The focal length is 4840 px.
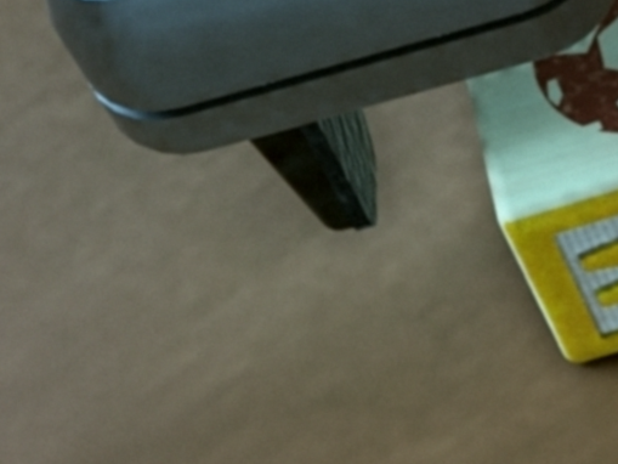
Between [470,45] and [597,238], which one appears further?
[597,238]

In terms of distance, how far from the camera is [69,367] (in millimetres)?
505

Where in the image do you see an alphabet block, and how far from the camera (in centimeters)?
(614, 197), 46.2 centimeters

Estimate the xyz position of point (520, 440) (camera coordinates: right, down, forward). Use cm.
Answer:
(2.1, 2.1, 48.6)

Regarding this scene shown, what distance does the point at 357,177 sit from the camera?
18.61 inches

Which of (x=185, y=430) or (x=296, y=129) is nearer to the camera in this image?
(x=296, y=129)

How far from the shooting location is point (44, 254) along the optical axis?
0.513 meters

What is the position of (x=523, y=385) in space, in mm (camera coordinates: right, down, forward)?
(22, 15, 489)

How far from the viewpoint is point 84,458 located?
19.64 inches

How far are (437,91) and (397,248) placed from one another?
0.019 meters

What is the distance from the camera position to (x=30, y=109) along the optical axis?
52.2cm

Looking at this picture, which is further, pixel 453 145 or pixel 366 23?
pixel 453 145

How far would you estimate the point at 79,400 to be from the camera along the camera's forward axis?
1.648 ft

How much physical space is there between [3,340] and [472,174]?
5.2 cm

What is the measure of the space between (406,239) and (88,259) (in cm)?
3.5

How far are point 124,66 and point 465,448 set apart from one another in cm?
13.4

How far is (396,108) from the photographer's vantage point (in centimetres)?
50.9

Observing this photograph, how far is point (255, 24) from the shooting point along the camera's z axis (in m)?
0.358
